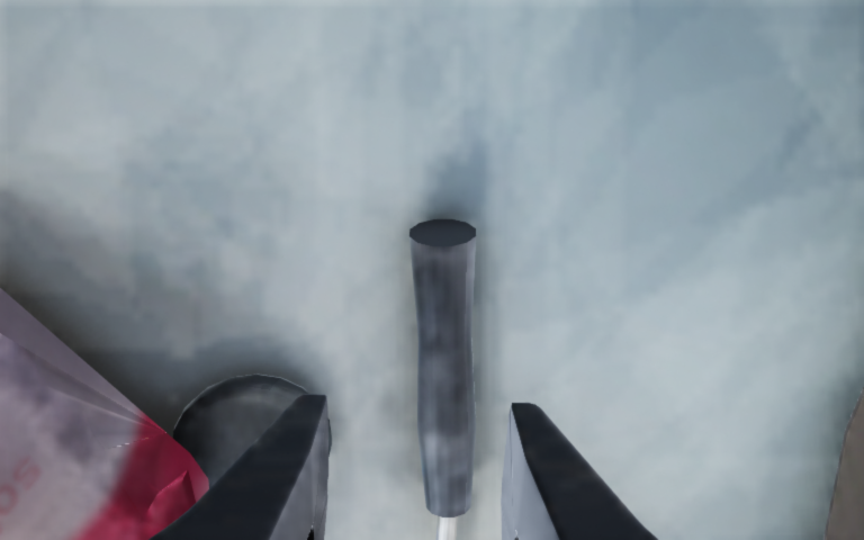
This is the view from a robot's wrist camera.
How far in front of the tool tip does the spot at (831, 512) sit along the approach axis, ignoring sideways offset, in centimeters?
about 0.9 centimeters

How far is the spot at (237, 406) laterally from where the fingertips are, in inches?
0.9 inches left

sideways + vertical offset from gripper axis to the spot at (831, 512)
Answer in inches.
2.1 inches right; 0.8 inches down

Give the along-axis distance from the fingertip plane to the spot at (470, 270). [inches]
about 0.5 inches

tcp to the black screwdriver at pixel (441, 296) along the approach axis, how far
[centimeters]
about 1.1 centimeters

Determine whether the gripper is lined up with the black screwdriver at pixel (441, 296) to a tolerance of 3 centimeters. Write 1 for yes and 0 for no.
1

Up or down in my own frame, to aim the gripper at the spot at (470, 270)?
up

